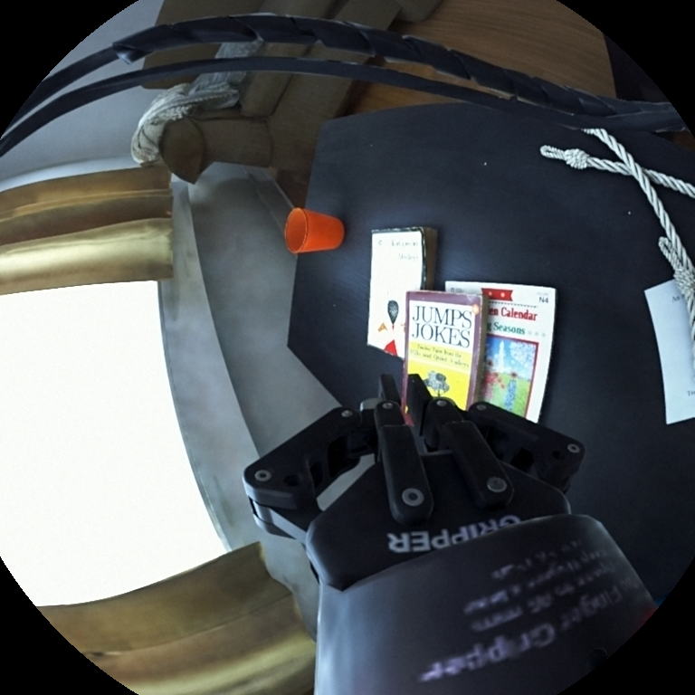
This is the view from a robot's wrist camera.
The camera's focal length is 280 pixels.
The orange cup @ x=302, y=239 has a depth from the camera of 47.5cm.
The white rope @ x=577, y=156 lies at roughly 15.1cm from the camera.
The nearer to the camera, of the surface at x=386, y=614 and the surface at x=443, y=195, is the surface at x=386, y=614.
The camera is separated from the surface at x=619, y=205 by 14.5cm.
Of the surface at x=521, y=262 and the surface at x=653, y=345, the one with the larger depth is the surface at x=521, y=262.
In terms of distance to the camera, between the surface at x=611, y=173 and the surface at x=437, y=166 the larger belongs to the surface at x=437, y=166.
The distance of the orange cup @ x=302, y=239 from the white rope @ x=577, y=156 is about 43.8cm.
